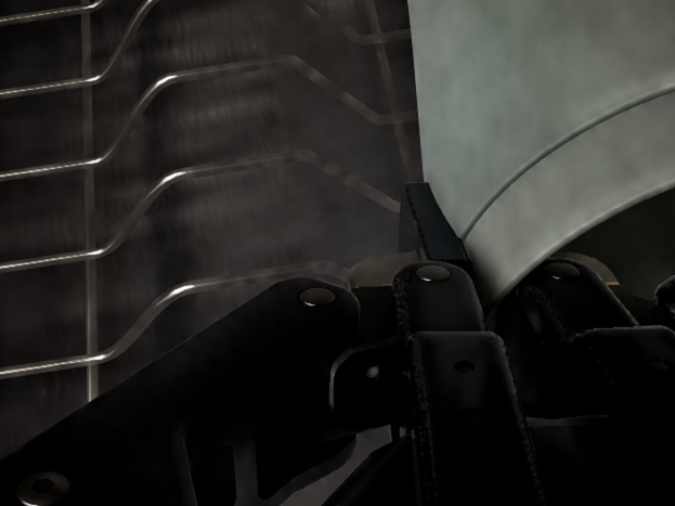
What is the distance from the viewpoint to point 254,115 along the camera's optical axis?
283 mm

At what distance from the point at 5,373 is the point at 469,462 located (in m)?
0.161

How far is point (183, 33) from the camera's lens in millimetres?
302

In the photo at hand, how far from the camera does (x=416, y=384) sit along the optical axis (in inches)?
3.79

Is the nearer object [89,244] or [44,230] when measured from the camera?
[89,244]

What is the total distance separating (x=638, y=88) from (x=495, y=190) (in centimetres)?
2.5

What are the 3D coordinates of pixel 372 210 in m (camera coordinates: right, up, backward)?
(0.011, 0.013, -0.263)

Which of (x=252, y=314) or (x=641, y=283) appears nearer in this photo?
(x=252, y=314)

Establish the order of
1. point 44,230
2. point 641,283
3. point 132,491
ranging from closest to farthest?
point 132,491 → point 641,283 → point 44,230

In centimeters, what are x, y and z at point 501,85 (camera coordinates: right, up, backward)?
(2.7, 2.8, -14.5)

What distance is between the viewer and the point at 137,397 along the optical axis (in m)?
0.099

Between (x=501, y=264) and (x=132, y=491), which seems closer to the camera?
(x=132, y=491)

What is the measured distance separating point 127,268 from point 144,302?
1.3 centimetres

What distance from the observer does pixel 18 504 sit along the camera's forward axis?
0.084m

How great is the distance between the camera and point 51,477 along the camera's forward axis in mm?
87

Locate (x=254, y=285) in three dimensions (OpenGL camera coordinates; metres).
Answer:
(-0.025, -0.010, -0.253)

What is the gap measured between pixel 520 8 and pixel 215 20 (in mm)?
175

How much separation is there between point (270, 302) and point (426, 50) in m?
0.082

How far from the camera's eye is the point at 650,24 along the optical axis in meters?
0.133

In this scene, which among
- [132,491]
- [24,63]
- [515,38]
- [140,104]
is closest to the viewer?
[132,491]

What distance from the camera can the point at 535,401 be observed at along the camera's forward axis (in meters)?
0.133

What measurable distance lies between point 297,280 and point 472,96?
5.0 cm

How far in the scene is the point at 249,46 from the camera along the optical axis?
0.297 metres
